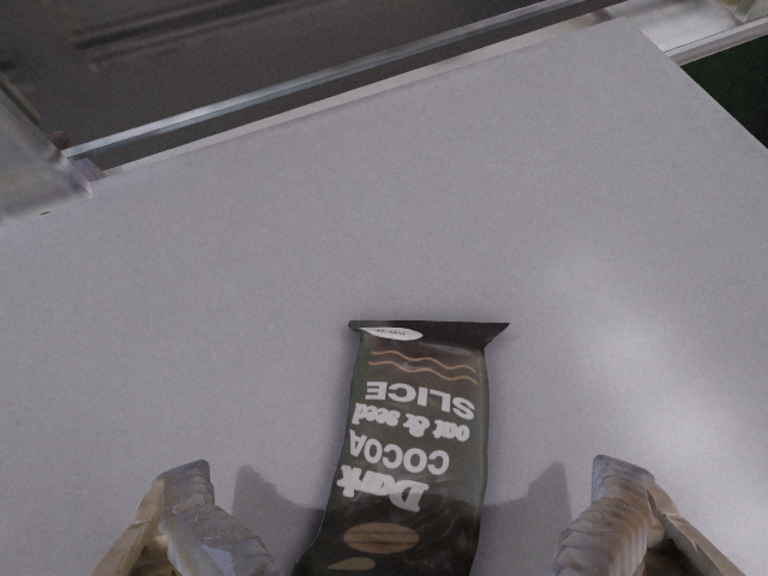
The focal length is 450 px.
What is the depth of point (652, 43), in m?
0.320
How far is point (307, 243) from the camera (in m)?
0.249
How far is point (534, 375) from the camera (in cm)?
21.5
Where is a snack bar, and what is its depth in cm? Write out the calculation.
Position in the image: (401, 441)
Opposite edges: (343, 441), (487, 462)
Size in the image = √((487 − 343)² + (462 − 441)²) = 146 px
True size ≈ 6.0 cm
Depth = focal length × true size / size in the image = 450 × 6.0 / 146 = 18.5 cm
